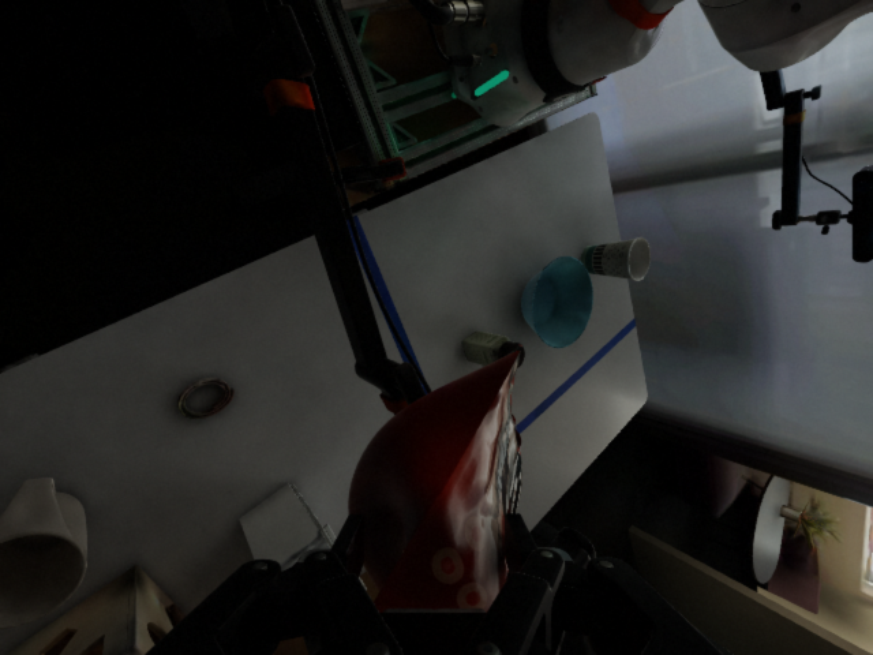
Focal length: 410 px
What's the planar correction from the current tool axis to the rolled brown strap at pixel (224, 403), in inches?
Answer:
left 10.1, up 0.7
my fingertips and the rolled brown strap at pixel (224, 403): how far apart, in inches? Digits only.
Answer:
15.7
